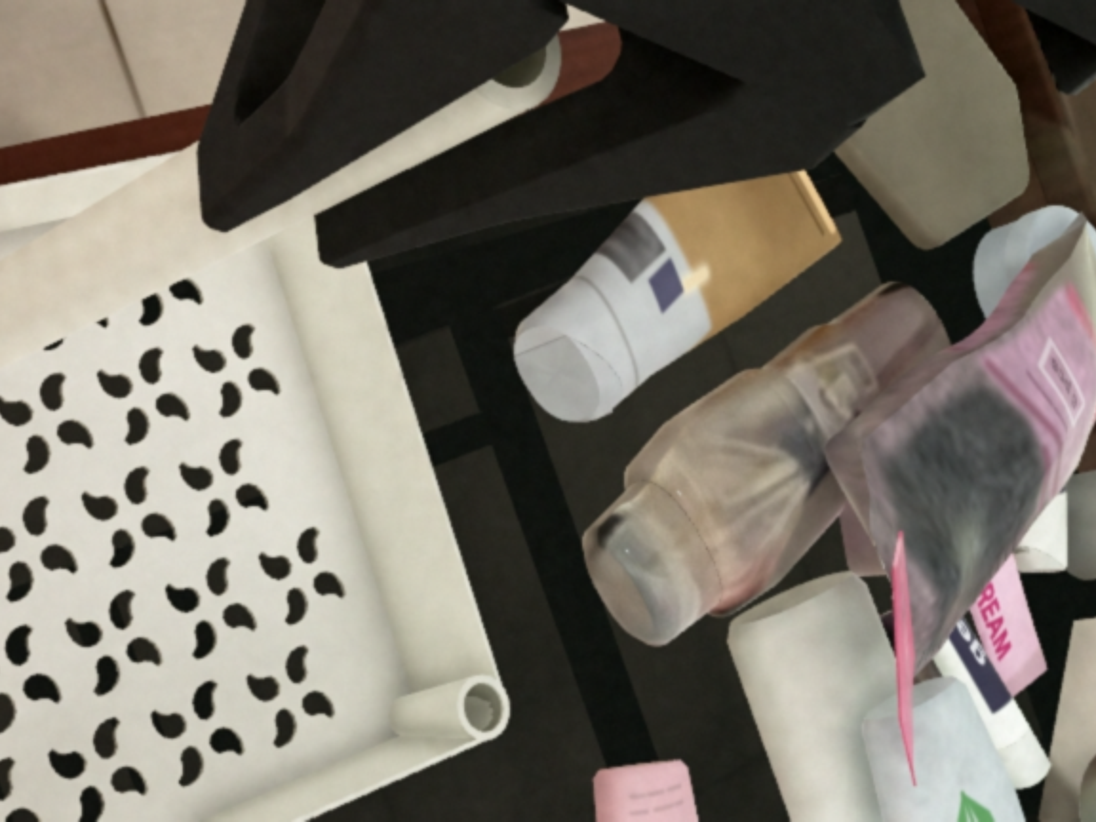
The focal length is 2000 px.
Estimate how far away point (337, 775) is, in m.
0.581
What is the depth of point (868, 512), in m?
0.637
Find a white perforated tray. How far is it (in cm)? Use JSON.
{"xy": [335, 339], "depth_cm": 60.7}
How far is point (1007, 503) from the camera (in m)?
0.699
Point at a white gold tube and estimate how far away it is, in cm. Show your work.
Location: (676, 292)
Endpoints: (623, 220), (709, 338)
Size in pixels = √((709 − 623)² + (338 − 220)²) = 146 px
Actual size ≈ 5.2 cm
Distance = focal length × actual size ÷ size in pixels = 2000 × 5.2 ÷ 146 = 71.2 cm
